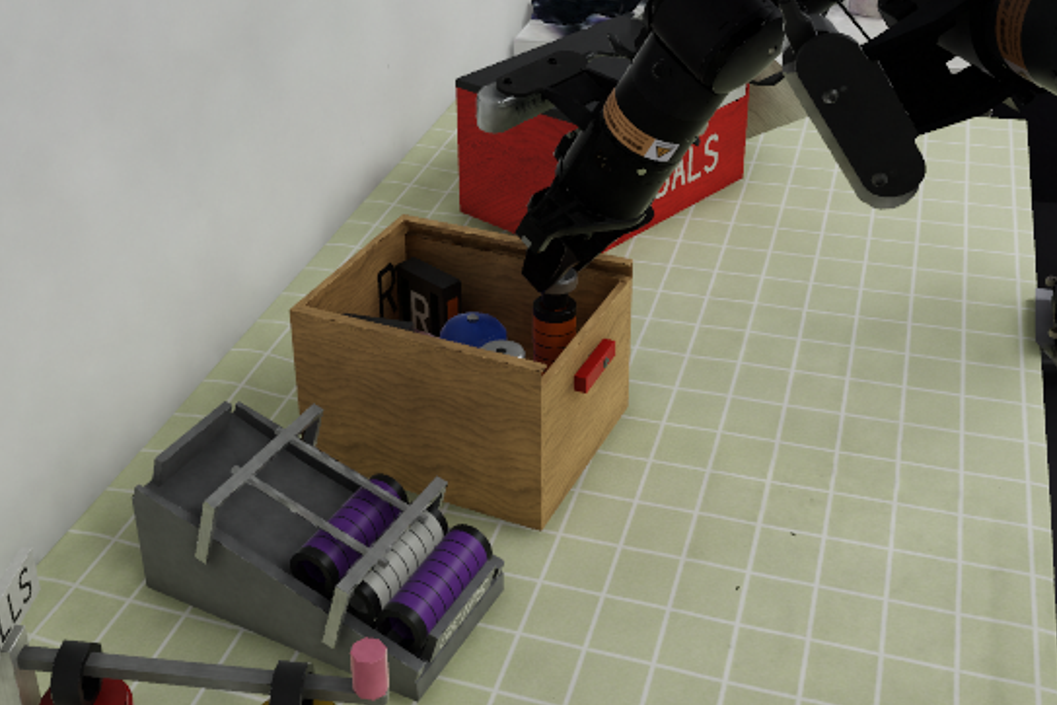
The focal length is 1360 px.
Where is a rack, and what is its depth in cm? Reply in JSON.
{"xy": [213, 532], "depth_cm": 78.9}
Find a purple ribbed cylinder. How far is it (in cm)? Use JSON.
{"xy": [429, 602], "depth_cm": 75.8}
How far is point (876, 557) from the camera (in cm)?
83.7
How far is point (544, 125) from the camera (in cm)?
117.8
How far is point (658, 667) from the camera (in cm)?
76.7
